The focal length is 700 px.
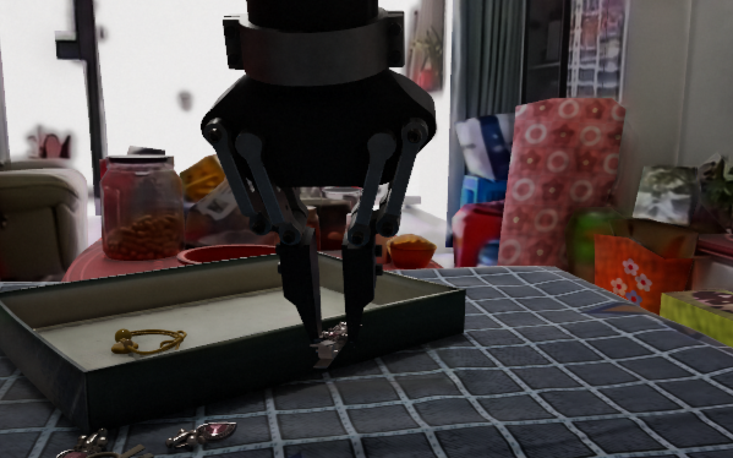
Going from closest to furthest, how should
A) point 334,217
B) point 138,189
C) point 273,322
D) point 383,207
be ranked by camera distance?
1. point 383,207
2. point 273,322
3. point 138,189
4. point 334,217

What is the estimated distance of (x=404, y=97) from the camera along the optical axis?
26.9 centimetres

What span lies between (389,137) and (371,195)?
2.5 centimetres

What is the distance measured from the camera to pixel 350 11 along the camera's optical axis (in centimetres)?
24.8

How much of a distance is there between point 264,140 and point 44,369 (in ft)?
0.73

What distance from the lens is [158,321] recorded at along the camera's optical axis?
21.72 inches

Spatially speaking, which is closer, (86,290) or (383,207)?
(383,207)

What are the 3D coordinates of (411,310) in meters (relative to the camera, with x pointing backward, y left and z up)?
(-0.496, -0.032, -0.058)

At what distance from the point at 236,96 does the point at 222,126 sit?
0.52 inches

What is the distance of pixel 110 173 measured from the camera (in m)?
1.38

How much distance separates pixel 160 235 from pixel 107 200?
12.4 cm

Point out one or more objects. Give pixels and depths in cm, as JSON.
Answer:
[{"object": "pink heart jewelry", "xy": [214, 430], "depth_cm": 35.4}, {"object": "yellow hair tie", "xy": [125, 344], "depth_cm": 46.9}]

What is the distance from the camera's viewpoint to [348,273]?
0.31 meters

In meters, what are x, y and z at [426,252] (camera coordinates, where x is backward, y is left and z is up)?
(-1.300, -0.110, -0.044)

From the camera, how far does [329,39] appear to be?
244 mm

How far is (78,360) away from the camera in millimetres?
461

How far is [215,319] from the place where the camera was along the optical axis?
21.94 inches

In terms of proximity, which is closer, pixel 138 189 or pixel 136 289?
pixel 136 289
